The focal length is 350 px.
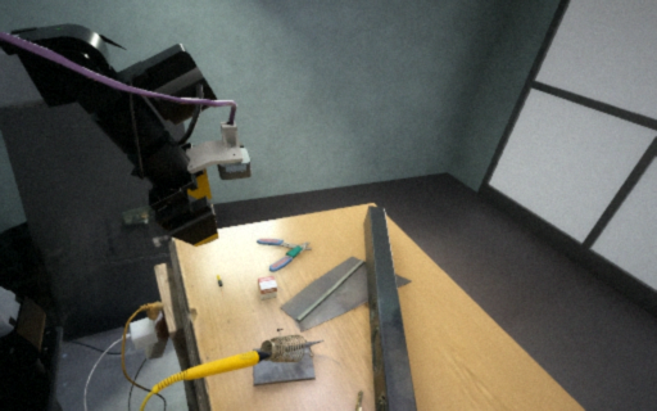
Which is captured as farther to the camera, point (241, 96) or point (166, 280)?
point (241, 96)

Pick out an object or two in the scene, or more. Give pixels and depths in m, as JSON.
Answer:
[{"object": "soldering iron stand", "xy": [299, 370], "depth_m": 0.627}, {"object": "grey metal plate", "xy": [318, 297], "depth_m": 0.783}, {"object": "long dark grey beam", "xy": [390, 383], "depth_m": 0.566}, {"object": "yellow soldering iron", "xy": [231, 364], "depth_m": 0.512}, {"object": "white charger", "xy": [137, 328], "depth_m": 0.778}]

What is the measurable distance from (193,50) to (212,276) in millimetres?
1542

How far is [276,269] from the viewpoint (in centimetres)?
83.1

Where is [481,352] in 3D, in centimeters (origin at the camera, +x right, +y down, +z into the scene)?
(31.9, 30.6, 72.4)

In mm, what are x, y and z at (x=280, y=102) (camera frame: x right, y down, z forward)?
(-313, -671, 2260)

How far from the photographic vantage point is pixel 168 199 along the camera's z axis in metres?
0.419

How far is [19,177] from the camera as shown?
1.278 m

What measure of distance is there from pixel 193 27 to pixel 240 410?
6.122 feet

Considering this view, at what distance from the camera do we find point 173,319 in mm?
749

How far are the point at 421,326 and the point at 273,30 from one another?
185.6cm

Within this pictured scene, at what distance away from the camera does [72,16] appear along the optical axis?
1.583m

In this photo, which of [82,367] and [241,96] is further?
[241,96]

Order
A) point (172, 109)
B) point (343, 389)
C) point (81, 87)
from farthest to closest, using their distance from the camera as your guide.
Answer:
point (343, 389) > point (172, 109) > point (81, 87)

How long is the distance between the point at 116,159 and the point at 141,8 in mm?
820

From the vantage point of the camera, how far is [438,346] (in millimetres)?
722

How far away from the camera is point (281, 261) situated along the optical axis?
0.853m

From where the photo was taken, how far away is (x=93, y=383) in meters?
1.343
